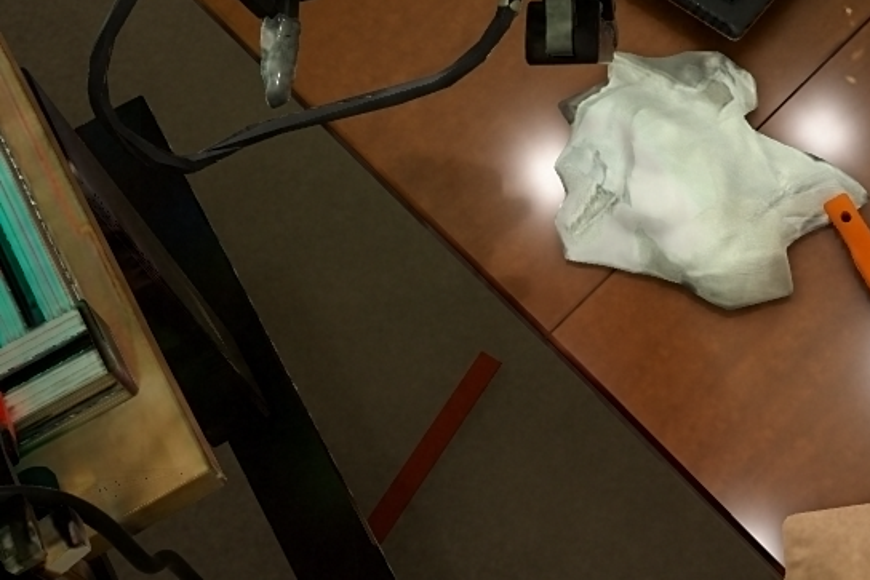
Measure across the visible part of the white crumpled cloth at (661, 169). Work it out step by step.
Real span ~ 15.2 cm
Edges: (583, 91), (787, 295)
Apparent span = sqrt((787 - 583)**2 + (295 - 91)**2) = 288 px
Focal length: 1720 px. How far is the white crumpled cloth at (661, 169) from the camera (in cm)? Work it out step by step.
Distance = focal length * real span / apparent span = 1720 * 15.2 / 288 = 90.8 cm
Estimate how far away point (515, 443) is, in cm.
162.2
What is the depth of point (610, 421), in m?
1.626
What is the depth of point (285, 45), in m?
0.543
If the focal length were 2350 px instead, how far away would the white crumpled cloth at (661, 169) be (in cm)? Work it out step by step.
Distance = focal length * real span / apparent span = 2350 * 15.2 / 288 = 124.0 cm
